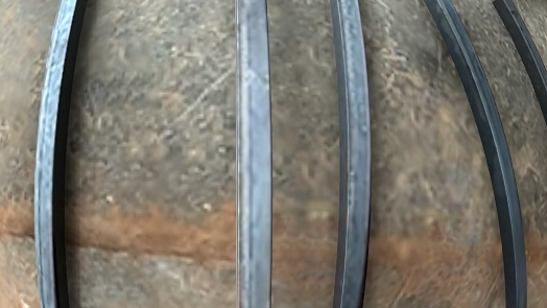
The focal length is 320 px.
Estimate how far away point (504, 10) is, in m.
0.121
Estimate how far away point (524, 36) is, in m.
0.117
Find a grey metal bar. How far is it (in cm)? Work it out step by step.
Location: (250, 137)
Edge pixels: (236, 197), (272, 197)
Span in the image = 272 − 236 = 36 px
True span ≈ 1.1 cm
Distance from the camera = focal length × true span ÷ span in the image = 320 × 1.1 ÷ 36 = 9.8 cm
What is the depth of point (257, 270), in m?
0.097
